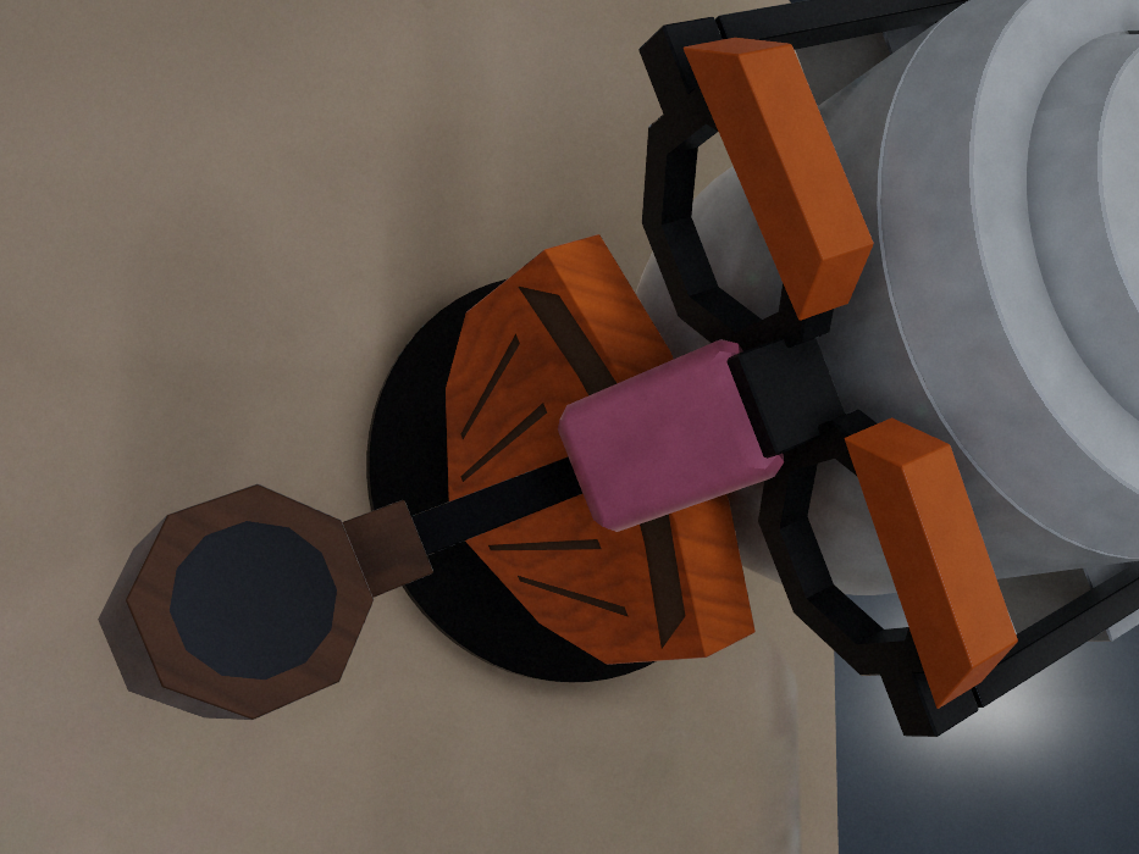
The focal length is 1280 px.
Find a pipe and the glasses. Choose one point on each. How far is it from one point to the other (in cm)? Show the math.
Pipe: at (252, 622), depth ~ 14.0 cm
Glasses: at (763, 428), depth ~ 15.3 cm
Gap in the image plane ~ 6.0 cm
Depth gap = 15.3 - 14.0 = 1.3 cm
Total distance = sqrt(gap in the image plane**2 + depth gap**2) = sqrt(6.0**2 + 1.3**2) = 6.1 cm
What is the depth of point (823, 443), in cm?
15.6
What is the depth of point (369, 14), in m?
0.32
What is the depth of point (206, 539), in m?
0.14
